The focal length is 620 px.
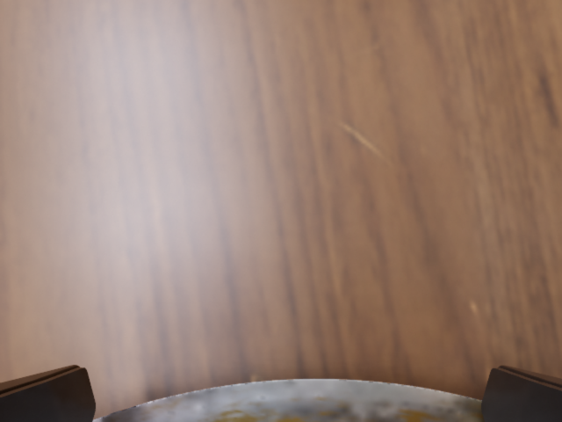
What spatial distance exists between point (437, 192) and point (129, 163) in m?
0.075

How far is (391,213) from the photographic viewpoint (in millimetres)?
149

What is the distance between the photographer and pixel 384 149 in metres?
0.151

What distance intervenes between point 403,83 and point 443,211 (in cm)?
3.3

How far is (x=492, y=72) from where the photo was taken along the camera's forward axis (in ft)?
0.503

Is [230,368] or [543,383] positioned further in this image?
[230,368]

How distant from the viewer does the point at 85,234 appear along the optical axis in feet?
0.488

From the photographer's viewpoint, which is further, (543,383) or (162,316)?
(162,316)

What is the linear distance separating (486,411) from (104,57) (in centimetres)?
11.9

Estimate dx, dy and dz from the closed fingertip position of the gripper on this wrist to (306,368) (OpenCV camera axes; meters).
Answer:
(0.005, 0.004, 0.029)

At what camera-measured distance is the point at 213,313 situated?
146mm

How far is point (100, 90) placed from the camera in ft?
0.504

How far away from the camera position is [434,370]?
143 millimetres

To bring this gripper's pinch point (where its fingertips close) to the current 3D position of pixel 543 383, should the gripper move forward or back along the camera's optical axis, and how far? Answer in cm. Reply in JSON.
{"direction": "back", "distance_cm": 2.4}

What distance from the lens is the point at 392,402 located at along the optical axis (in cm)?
12.7

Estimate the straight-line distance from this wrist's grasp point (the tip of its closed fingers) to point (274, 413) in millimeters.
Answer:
17

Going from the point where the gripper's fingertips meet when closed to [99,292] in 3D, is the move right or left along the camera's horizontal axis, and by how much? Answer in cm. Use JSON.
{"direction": "left", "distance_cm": 4.4}

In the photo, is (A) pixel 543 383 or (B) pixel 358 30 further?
(B) pixel 358 30

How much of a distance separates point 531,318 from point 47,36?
0.449 ft

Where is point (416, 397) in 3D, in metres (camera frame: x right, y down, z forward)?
(0.028, 0.038, 0.126)

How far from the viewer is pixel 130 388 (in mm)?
143

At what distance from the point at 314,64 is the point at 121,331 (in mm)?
80

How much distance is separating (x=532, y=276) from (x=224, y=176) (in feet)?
0.253

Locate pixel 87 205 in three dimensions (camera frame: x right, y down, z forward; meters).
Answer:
(-0.047, -0.001, 0.150)

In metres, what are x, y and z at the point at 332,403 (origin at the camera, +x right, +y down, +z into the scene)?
(0.011, 0.040, 0.128)
